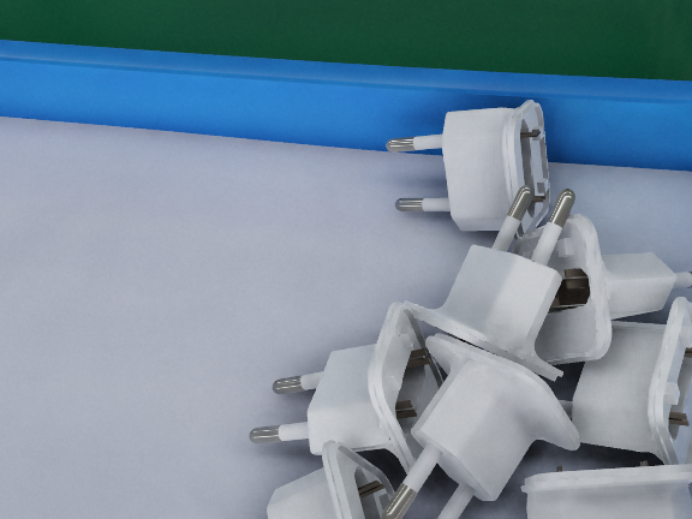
From where the picture was taken, the surface at [129, 475] is about 218 mm away.
The range from the camera to the surface at [120, 481] is 218 mm.
Seen from the camera, the surface at [71, 459] lies at a depth of 222 mm.
Between the surface at [266, 29] and the surface at [648, 479], the one lying at greater depth is the surface at [266, 29].
Relative to the camera, the surface at [266, 218] sits at a depth of 264 mm.
